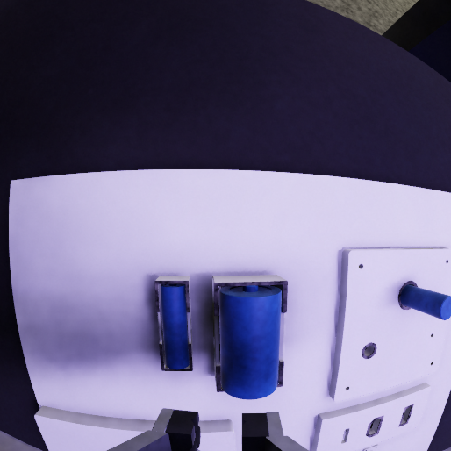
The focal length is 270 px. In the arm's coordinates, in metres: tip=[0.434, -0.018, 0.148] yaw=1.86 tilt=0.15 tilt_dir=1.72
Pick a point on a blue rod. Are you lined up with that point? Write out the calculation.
Blue rod: pixel (418, 300)
Spot straight below the gripper: (213, 356)
Offset right in the picture ≈ 0.132 m
Offset up in the picture ≈ 0.033 m
Picture right, in the arm's axes = (cos(yaw), sin(yaw)) = (cos(1.86), sin(1.86)) = (-0.285, 0.958)
Picture up, in the arm's axes = (-sin(yaw), cos(yaw)) = (-0.958, -0.285)
Move = offset right × picture right + offset up × picture up = 0.132 × (-0.285, 0.958) + 0.033 × (-0.958, -0.285) = (-0.069, 0.117) m
Target = tip + move = (0.434, -0.018) + (-0.069, 0.117) = (0.365, 0.099) m
Distance to move = √((-0.069)² + 0.117²) = 0.136 m
Lined up (within 0.02 m)? 0.136 ≥ 0.02, so no
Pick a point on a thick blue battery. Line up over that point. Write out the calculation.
Thick blue battery: pixel (254, 324)
Spot straight below the gripper: (213, 356)
Offset right in the picture ≈ 0.020 m
Offset up in the picture ≈ 0.033 m
Picture right, in the arm's axes = (cos(yaw), sin(yaw)) = (cos(1.86), sin(1.86)) = (-0.285, 0.958)
Picture up, in the arm's axes = (-sin(yaw), cos(yaw)) = (-0.958, -0.285)
Move = offset right × picture right + offset up × picture up = 0.020 × (-0.285, 0.958) + 0.033 × (-0.958, -0.285) = (-0.037, 0.010) m
Target = tip + move = (0.434, -0.018) + (-0.037, 0.010) = (0.397, -0.008) m
Distance to move = √((-0.037)² + 0.010²) = 0.038 m
Lined up before the move (within 0.02 m)? 0.038 ≥ 0.02, so no
